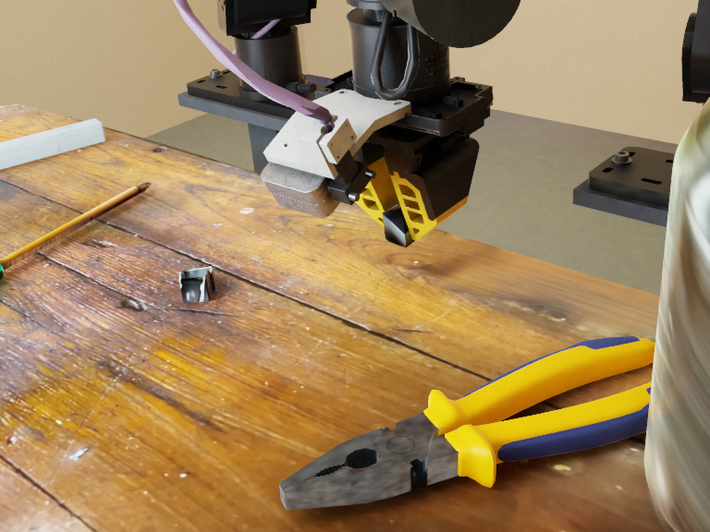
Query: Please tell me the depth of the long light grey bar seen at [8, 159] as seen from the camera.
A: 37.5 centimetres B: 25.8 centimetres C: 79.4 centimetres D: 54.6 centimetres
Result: C
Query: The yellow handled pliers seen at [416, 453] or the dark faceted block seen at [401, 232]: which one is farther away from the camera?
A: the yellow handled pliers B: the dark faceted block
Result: B
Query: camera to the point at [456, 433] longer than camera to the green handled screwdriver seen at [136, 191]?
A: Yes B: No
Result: B
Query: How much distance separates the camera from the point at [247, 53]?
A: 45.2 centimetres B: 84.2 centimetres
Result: B
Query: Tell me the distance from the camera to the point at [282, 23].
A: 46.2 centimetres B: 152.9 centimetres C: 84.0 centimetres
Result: C
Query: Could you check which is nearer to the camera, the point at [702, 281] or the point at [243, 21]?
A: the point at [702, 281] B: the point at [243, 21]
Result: A
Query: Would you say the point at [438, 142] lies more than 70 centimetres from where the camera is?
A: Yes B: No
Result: B
